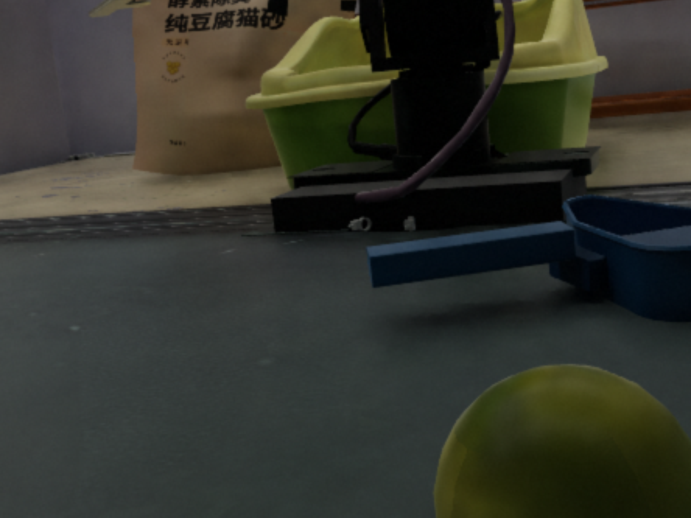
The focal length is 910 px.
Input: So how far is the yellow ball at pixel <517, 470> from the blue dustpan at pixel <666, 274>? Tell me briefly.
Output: Roughly 0.191 metres.
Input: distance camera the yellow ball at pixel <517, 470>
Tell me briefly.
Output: Maybe 0.131 metres.
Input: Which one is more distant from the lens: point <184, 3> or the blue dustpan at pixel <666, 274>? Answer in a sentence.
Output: Point <184, 3> sits farther back.
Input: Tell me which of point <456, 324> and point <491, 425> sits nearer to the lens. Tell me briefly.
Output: Going with point <491, 425>.
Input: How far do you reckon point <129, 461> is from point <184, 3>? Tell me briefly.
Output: roughly 0.899 metres
